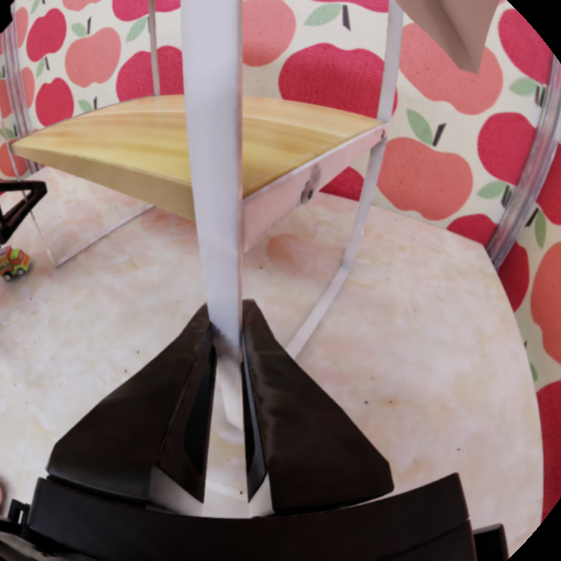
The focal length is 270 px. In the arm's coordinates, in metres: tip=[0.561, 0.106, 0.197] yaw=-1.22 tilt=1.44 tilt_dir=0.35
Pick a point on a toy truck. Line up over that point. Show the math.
Toy truck: pixel (17, 264)
Where the gripper would land: (233, 403)
Gap right in the image ≈ -0.282 m
Gap up in the image ≈ 0.134 m
Image right, in the arm's axes = (cos(yaw), sin(yaw)) = (cos(-1.22), sin(-1.22)) = (0.344, -0.939)
Image up, in the arm's axes = (-sin(yaw), cos(yaw)) = (0.939, 0.344)
Move = gap right × image right + gap up × image up = -0.282 × (0.344, -0.939) + 0.134 × (0.939, 0.344) = (0.029, 0.311) m
Goal = tip + move = (0.561, 0.106) + (0.029, 0.311) = (0.590, 0.417) m
Length of the move = √(0.029² + 0.311²) = 0.312 m
Lined up already (within 0.02 m)? 0.312 ≥ 0.02, so no
